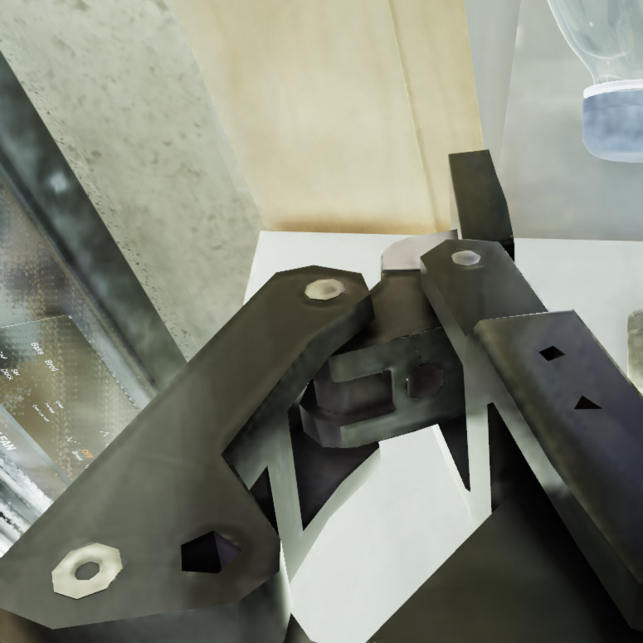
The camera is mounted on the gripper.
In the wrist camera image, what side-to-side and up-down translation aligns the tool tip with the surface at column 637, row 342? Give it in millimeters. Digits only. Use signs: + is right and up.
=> 22, -58
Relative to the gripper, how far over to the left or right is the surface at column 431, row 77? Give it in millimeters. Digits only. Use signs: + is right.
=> -27
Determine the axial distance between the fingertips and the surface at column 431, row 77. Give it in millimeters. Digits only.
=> 59
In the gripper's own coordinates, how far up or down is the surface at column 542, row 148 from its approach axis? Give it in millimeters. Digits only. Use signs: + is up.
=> -37
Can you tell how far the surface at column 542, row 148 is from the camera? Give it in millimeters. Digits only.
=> 291
